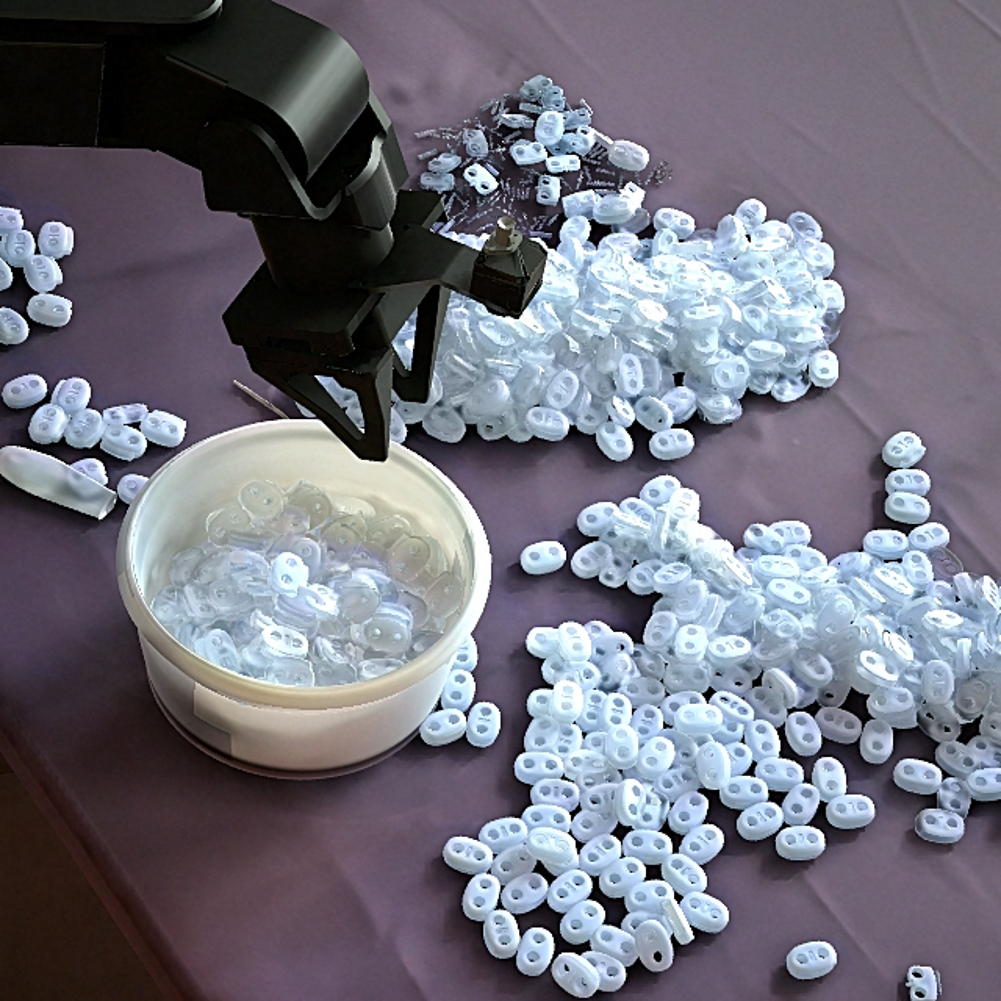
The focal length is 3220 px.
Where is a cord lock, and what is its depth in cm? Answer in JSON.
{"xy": [61, 241], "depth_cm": 167.0}
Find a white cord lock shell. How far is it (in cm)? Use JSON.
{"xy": [571, 981], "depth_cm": 140.4}
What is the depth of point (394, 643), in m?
1.466
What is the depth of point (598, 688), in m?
1.515
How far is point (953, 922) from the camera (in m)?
1.455
